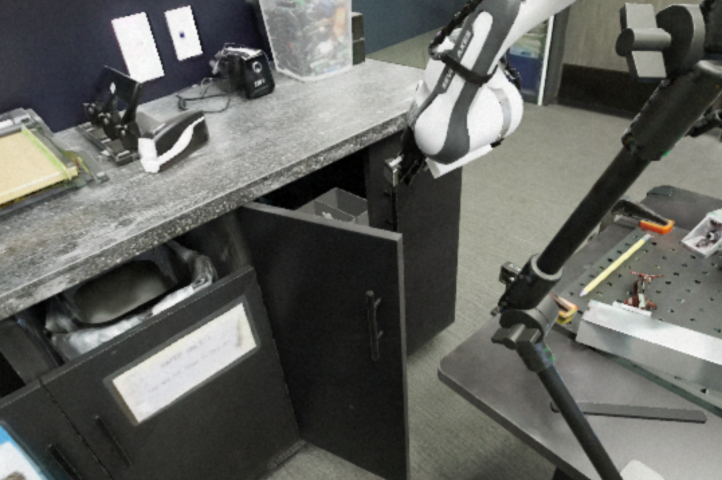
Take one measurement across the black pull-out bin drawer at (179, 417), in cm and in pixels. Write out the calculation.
Physical size: about 40.4 cm
Edges: (100, 461), (280, 363)
Size in pixels = sqrt((280 - 100)^2 + (461 - 363)^2) = 205 px
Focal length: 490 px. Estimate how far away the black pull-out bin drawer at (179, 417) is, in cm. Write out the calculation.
Depth = focal length * physical size / size in pixels = 490 * 40.4 / 205 = 96.6 cm
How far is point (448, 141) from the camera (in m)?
0.710
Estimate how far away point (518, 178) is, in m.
2.423
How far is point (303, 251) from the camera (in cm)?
84.9
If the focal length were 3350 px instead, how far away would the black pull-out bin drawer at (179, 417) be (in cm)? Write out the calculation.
Depth = focal length * physical size / size in pixels = 3350 * 40.4 / 205 = 660.2 cm
